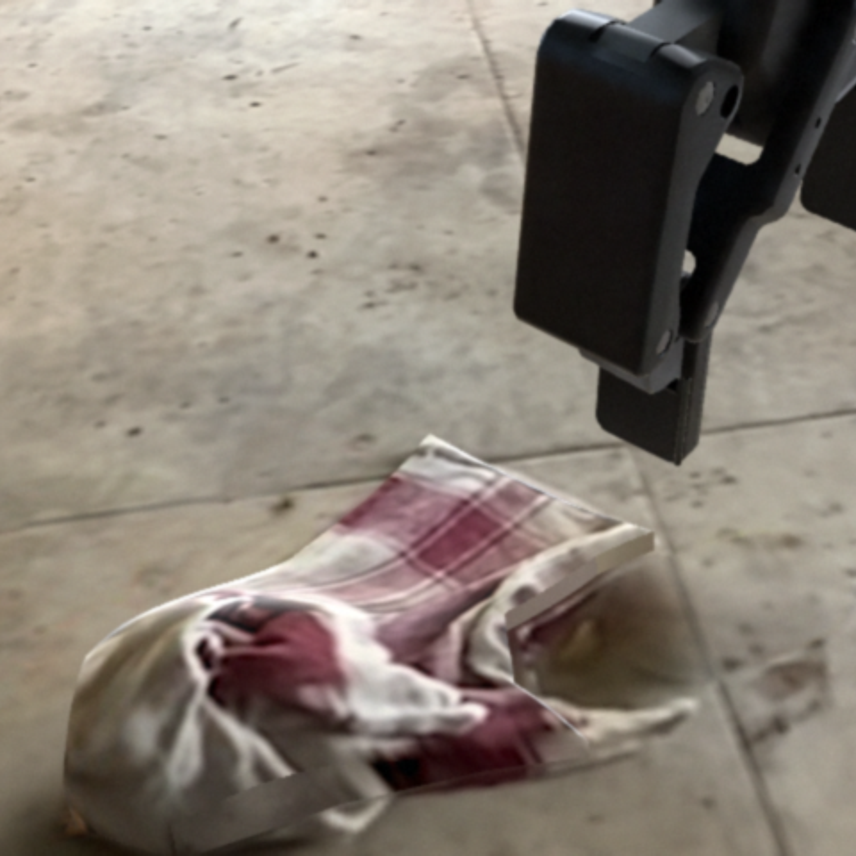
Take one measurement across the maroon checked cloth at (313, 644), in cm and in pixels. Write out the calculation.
Real span ≈ 25.0 cm
Endpoints: (71, 705), (608, 570)
Span in pixels = √((608 - 71)² + (705 - 570)²) = 554 px
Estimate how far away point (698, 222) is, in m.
0.286
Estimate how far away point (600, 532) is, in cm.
75.3
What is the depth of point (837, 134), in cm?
36.6
